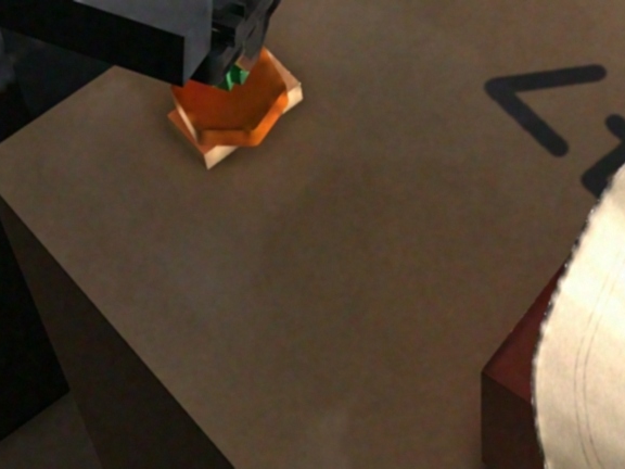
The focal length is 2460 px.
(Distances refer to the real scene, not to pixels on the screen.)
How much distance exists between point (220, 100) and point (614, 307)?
10.49 inches

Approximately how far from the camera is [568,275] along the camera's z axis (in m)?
0.92

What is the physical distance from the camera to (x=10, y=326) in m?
1.66

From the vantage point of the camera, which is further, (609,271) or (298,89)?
(298,89)

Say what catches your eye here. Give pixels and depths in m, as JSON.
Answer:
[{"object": "light rectangular block", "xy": [208, 160], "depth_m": 1.138}]

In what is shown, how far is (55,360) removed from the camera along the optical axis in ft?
5.71

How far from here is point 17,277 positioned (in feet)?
5.30

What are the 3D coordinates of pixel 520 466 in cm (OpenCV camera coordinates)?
(8.8, 9.8, 103.9)

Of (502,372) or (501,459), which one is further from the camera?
(501,459)

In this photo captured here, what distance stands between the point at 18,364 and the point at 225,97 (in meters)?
0.62

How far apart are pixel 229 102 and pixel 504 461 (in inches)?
8.37

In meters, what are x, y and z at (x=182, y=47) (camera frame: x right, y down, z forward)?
(-0.048, -0.070, 0.915)

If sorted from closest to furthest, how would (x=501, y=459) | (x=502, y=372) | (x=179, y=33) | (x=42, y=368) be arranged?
(x=179, y=33) < (x=502, y=372) < (x=501, y=459) < (x=42, y=368)

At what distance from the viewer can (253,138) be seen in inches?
44.30

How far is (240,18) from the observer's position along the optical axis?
0.98 m

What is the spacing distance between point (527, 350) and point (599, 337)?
6.1 cm

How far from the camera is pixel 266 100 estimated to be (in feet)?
3.69

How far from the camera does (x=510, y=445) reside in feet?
3.37
